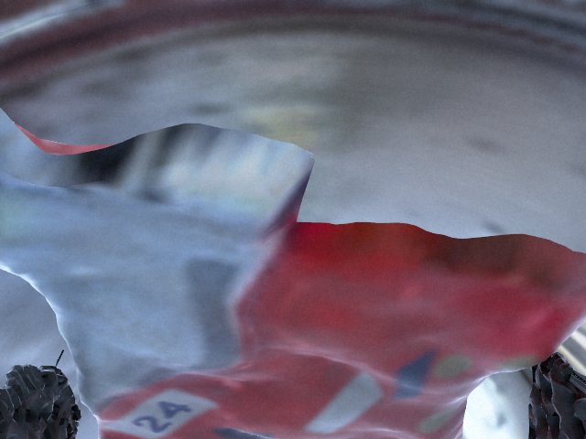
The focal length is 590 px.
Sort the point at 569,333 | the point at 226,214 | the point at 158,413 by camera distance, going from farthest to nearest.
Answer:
the point at 158,413 → the point at 569,333 → the point at 226,214

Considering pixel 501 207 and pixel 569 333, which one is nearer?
pixel 569 333

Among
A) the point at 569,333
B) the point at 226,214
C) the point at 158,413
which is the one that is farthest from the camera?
the point at 158,413

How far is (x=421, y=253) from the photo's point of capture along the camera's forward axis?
0.229 feet

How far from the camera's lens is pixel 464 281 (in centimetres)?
7.2

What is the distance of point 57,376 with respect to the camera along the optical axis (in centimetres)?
9.1

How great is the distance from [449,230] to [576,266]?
7.8cm

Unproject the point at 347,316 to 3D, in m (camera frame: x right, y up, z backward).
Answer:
(0.007, -0.013, -0.079)

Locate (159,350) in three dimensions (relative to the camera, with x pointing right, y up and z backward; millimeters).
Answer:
(-19, -19, -85)

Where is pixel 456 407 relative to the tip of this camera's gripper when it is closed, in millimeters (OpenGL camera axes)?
(29, -6, -11)

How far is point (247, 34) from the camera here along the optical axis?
77 mm

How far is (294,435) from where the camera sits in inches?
4.30

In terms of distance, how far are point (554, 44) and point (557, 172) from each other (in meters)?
0.033

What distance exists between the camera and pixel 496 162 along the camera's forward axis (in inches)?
4.05

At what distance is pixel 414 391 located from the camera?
3.78 inches

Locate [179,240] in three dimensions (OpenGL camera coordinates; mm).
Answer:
(-13, -2, -68)

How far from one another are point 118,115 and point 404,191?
0.223 feet

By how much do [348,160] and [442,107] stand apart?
3.2 centimetres

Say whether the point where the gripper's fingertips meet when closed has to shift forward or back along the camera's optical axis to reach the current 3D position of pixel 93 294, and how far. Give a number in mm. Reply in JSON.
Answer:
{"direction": "back", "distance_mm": 18}

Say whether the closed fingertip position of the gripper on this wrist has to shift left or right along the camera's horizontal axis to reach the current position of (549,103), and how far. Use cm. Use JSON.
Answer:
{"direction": "right", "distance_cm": 3.4}

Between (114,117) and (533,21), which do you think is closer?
(533,21)

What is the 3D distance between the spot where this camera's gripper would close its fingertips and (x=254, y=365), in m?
0.010

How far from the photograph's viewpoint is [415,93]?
3.50 inches

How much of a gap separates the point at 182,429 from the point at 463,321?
6.1 centimetres

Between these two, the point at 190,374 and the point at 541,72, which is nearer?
the point at 541,72

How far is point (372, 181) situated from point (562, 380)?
2.38 inches

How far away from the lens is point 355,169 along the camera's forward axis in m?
0.124
